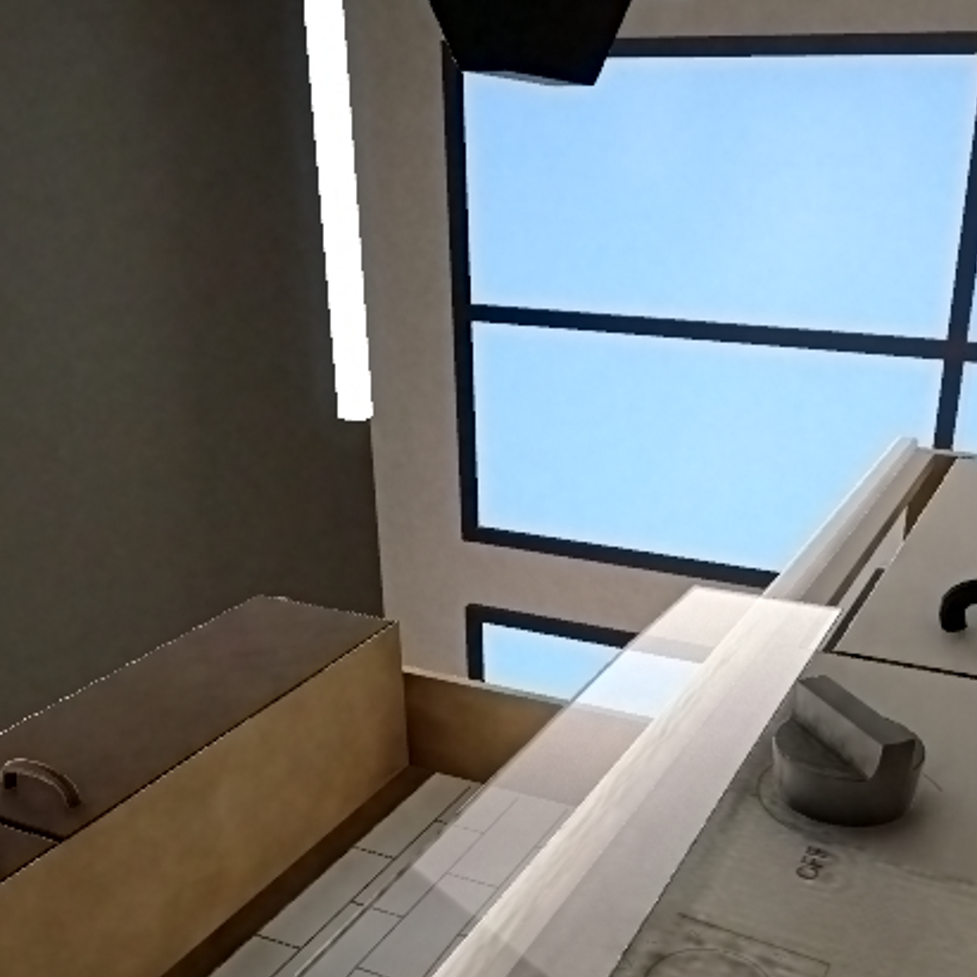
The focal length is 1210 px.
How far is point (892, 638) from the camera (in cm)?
41.6
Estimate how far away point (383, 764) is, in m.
0.841
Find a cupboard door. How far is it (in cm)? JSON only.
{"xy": [65, 788], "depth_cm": 60.4}
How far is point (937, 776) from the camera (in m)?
0.332
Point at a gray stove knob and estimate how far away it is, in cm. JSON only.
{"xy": [830, 745], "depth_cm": 31.5}
